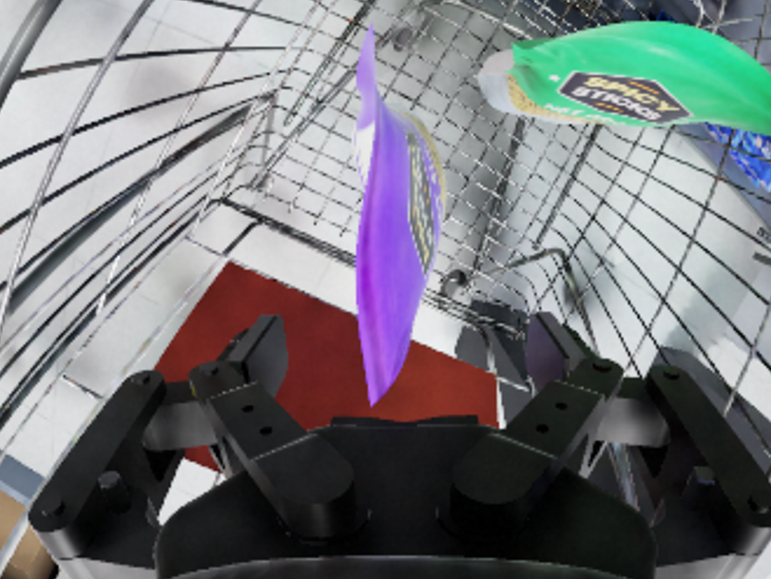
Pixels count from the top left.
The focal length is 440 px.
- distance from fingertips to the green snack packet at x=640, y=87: 8.1 inches.
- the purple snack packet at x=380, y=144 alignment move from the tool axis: Left 0.5 inches, then up 2.6 inches.
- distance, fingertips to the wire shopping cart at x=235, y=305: 8.2 inches.
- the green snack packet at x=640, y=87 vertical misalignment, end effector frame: Up 4.3 inches.
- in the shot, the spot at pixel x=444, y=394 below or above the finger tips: Below.
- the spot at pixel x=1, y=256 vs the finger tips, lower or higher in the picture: Higher.
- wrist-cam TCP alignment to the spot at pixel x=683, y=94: Right 6.4 inches, then up 4.2 inches.
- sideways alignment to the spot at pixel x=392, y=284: Left 0.3 inches.
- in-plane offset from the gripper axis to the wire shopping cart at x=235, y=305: Left 5.1 inches, then down 1.9 inches.
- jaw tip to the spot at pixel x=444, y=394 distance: 8.8 inches.
